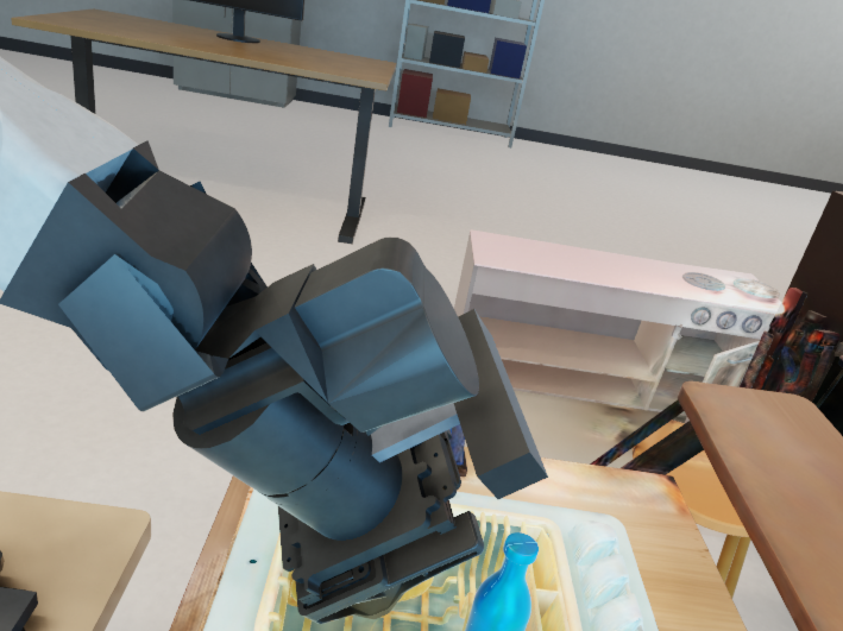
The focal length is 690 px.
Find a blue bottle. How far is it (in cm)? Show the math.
Position in the image: (494, 604)
Opposite edges: (475, 595), (531, 611)
Apparent span = √((531 − 475)² + (611 − 595)²) = 58 px
Actual span ≈ 3.0 cm
Depth = focal length × actual span ÷ apparent span = 690 × 3.0 ÷ 58 = 35.7 cm
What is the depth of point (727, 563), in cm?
121.9
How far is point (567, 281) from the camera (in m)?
2.087
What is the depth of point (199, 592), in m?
0.496
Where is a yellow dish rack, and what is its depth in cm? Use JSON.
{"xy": [546, 575], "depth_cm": 43.9}
